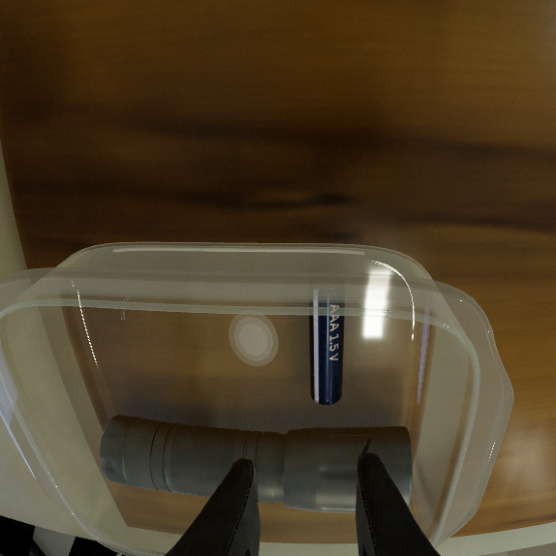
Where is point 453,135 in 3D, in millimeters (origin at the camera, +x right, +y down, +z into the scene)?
(47, -38, 121)

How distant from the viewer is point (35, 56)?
0.395 ft

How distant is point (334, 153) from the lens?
0.417 ft

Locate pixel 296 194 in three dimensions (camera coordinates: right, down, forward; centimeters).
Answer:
(0.5, -2.3, 13.4)

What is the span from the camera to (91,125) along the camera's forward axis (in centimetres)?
12.9

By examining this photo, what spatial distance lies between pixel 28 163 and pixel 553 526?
0.33 m

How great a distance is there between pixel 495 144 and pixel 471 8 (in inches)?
1.51

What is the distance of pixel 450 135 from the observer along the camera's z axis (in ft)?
0.40

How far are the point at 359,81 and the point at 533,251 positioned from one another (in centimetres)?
7.5

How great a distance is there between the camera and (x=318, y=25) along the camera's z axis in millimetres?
111

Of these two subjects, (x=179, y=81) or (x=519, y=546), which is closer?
(x=179, y=81)

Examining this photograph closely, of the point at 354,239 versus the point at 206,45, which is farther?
the point at 354,239

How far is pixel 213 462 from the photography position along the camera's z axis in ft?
0.51

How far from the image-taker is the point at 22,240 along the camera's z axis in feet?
0.49

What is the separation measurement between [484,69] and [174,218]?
97 mm

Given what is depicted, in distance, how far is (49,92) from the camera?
0.411 ft
